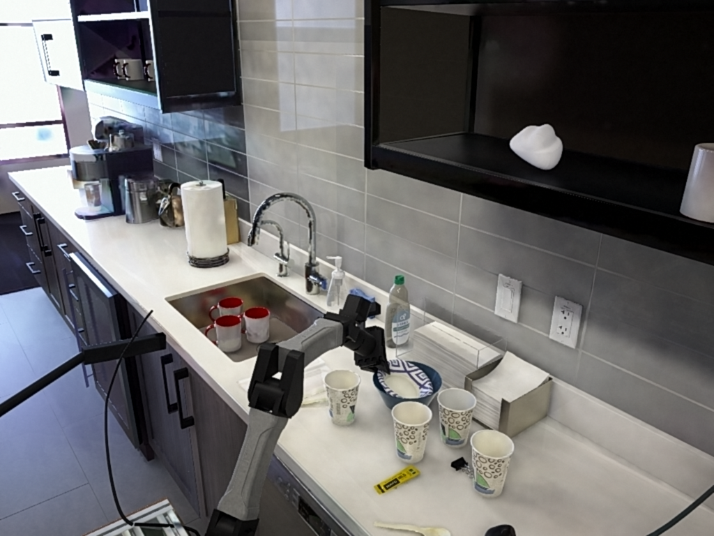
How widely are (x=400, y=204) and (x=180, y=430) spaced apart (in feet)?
3.74

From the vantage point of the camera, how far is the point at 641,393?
1.26m

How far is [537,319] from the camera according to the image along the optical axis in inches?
56.71

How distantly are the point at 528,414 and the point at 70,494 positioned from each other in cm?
194.1

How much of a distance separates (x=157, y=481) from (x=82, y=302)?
0.87m

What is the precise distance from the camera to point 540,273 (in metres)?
1.40

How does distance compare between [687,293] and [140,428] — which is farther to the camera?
[140,428]

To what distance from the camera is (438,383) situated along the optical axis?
150.0 cm

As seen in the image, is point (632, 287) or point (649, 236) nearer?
point (649, 236)

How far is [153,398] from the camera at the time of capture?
231.4 cm

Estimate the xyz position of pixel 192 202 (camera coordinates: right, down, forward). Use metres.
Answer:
(-0.635, -0.252, 2.259)

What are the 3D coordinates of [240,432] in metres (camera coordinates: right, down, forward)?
(-0.324, 0.455, 1.619)

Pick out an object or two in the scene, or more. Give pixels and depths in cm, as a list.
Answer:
- napkin holder [521,418]: 138.3 cm
- cup [498,449]: 123.2 cm
- paper towel roll [197,198]: 225.0 cm

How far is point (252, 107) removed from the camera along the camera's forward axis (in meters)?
2.33

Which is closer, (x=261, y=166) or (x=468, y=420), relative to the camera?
(x=468, y=420)

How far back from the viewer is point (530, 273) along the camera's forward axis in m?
1.43

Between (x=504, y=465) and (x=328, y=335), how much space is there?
1.456 ft

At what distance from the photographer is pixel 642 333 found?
4.039 feet
